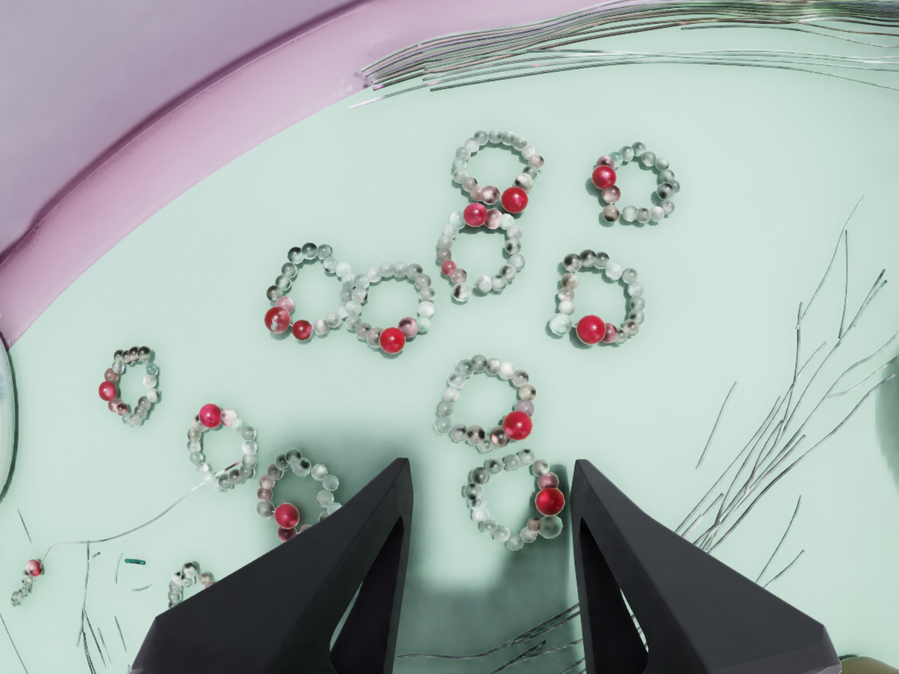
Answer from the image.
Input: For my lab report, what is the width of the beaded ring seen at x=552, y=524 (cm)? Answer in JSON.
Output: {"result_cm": 2.4}
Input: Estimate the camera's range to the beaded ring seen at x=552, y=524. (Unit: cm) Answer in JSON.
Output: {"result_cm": 11.9}
